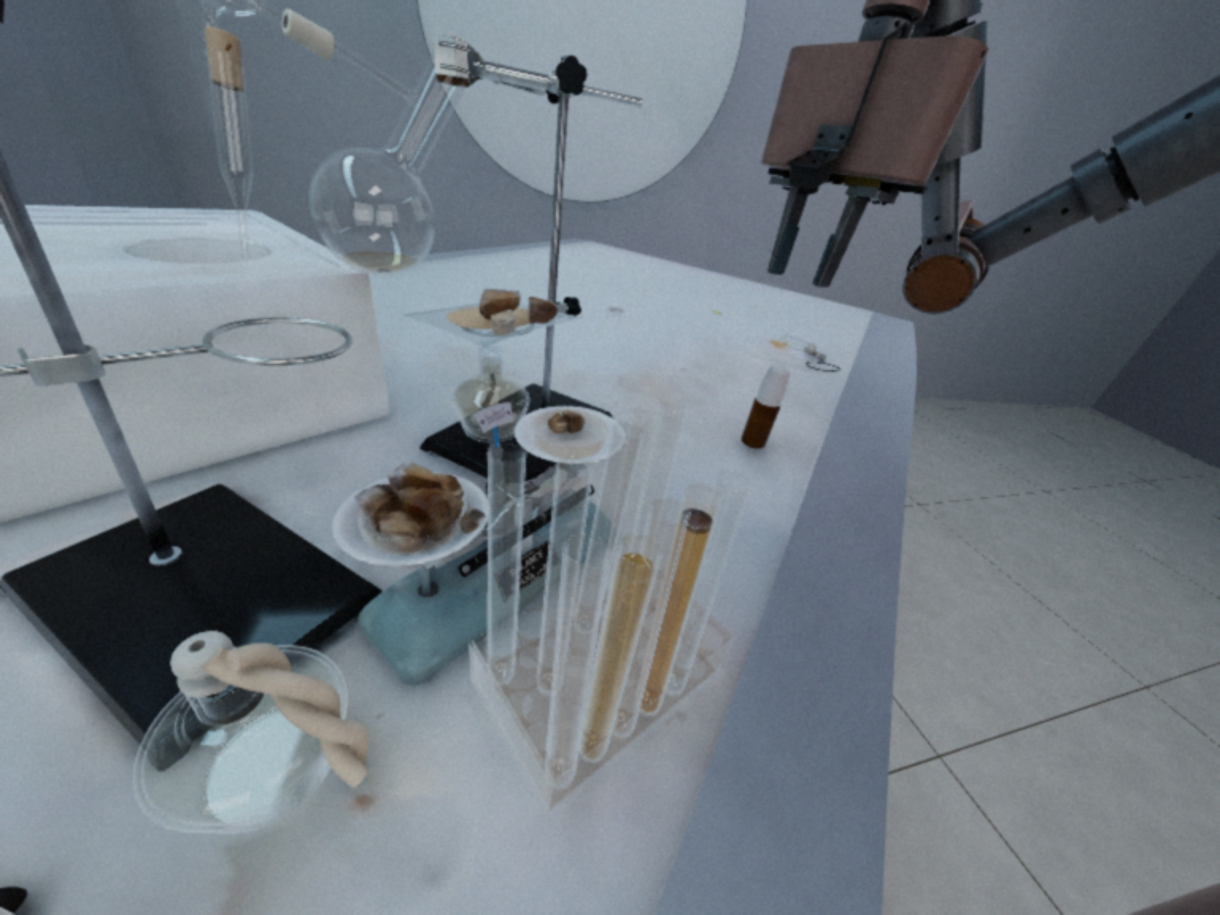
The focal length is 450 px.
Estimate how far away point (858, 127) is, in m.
0.355
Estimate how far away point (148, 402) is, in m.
0.358
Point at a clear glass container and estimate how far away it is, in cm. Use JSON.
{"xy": [220, 777], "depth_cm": 18.2}
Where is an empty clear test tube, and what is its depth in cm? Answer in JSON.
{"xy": [502, 474], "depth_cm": 19.8}
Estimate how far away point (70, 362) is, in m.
0.231
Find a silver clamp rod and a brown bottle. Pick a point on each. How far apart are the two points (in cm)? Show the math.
Silver clamp rod: at (456, 62), depth ≈ 36.6 cm
Brown bottle: at (756, 426), depth ≈ 55.1 cm
Difference across the image ≈ 41.2 cm
Depth difference = 55.1 - 36.6 = 18.5 cm
Straight-line distance = √(difference across the image² + depth difference²) = √(41.2² + 18.5²) = 45.2 cm
